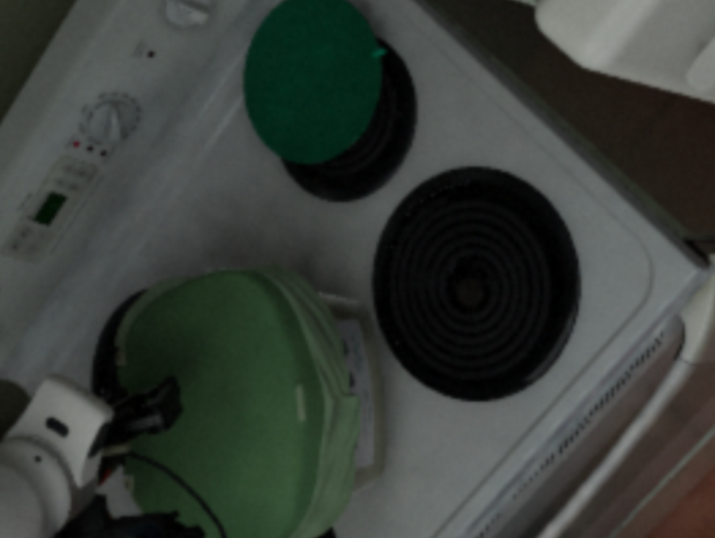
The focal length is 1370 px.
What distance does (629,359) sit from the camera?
55.93 inches

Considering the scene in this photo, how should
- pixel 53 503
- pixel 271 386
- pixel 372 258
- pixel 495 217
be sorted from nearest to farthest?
pixel 53 503, pixel 271 386, pixel 495 217, pixel 372 258

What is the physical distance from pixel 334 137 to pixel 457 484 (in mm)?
400

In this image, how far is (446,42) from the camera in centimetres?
147.7

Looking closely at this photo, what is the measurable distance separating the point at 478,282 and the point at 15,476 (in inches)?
22.59

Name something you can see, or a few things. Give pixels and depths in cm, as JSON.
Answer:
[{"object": "green round burner cover", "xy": [312, 107], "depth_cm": 154.4}, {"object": "small drip pan", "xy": [369, 184], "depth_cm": 153.1}, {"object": "large drip pan", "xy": [547, 222], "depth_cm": 141.2}]

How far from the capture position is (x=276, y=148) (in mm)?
1577

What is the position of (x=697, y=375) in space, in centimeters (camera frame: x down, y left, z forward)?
(12.4, -39.9, 165.3)

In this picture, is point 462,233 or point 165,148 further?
point 165,148

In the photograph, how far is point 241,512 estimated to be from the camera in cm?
135.5

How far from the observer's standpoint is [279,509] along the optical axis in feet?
4.41

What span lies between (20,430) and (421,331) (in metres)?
0.52

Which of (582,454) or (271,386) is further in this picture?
(582,454)

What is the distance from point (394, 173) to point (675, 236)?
31.7 centimetres

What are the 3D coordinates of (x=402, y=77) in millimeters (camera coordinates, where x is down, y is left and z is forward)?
(-210, -49, 1507)

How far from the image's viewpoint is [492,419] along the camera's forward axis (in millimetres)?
1453

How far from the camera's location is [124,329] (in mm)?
1429

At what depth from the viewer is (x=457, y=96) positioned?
1475 mm
